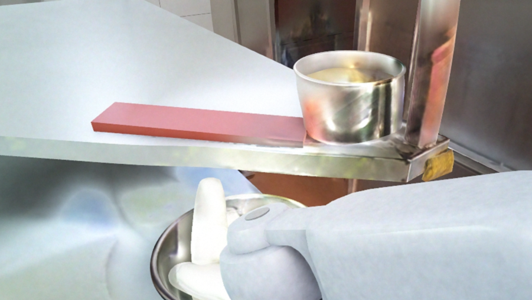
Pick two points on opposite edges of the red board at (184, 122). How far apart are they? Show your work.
Physical size ≈ 26.1 cm
Opposite edges: (97, 116), (306, 132)
Apparent size = √((306 − 97)² + (132 − 116)²) = 210 px
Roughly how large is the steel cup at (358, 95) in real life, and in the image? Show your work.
Physical size ≈ 12.1 cm
Opposite edges: (300, 102), (404, 90)
Apparent size = √((404 − 300)² + (102 − 90)²) = 105 px
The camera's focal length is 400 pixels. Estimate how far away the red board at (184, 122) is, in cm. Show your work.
Distance from the camera = focal length × physical size ÷ apparent size = 400 × 26.1 ÷ 210 = 49.7 cm
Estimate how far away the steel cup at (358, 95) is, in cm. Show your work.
Distance from the camera = focal length × physical size ÷ apparent size = 400 × 12.1 ÷ 105 = 46.1 cm
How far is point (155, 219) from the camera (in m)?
0.934
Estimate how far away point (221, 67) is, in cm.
70.8
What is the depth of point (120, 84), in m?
0.635
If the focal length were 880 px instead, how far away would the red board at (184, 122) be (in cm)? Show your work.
Distance from the camera = focal length × physical size ÷ apparent size = 880 × 26.1 ÷ 210 = 109.4 cm
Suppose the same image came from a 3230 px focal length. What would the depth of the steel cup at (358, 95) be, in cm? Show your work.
Distance from the camera = focal length × physical size ÷ apparent size = 3230 × 12.1 ÷ 105 = 372.2 cm
